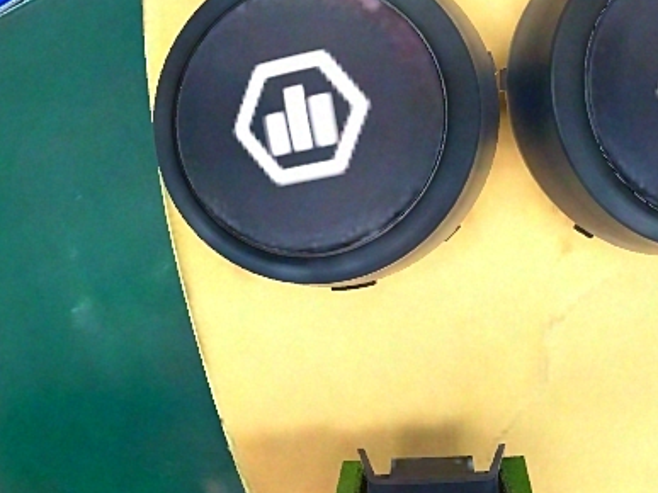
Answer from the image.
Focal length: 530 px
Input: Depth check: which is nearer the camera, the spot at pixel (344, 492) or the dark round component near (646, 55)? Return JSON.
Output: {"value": "dark round component near (646, 55)"}
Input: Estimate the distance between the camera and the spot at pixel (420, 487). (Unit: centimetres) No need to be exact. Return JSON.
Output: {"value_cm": 13}
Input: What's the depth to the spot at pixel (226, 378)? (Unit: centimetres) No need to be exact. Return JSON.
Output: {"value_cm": 17}
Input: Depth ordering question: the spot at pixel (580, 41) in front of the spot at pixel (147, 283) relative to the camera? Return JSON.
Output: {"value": true}
